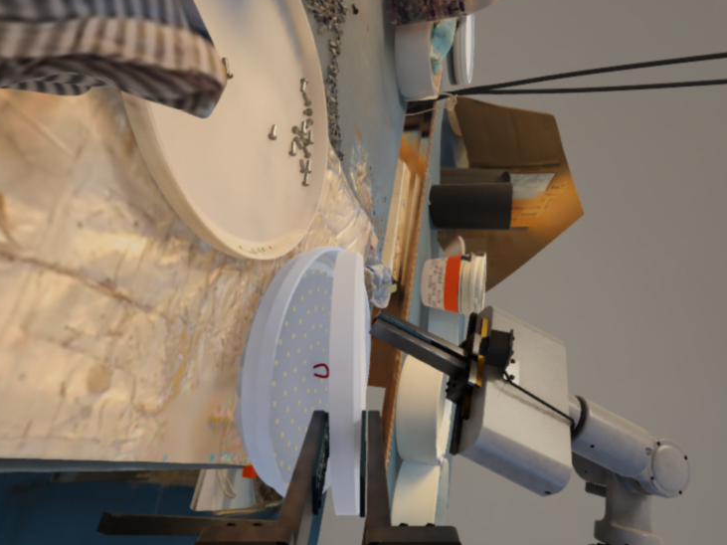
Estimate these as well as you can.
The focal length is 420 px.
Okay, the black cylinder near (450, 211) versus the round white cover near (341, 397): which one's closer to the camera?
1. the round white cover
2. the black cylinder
1
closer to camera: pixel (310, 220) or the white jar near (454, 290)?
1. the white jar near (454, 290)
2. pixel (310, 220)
2
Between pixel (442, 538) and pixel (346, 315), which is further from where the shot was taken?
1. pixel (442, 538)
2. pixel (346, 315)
2
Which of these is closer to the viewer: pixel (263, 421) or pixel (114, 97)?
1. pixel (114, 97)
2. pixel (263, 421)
1
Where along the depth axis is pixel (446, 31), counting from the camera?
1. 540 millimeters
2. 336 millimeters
1
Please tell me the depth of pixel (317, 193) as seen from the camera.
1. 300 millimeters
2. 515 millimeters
1
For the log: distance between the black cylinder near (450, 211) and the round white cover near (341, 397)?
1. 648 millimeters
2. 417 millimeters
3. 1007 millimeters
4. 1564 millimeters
1
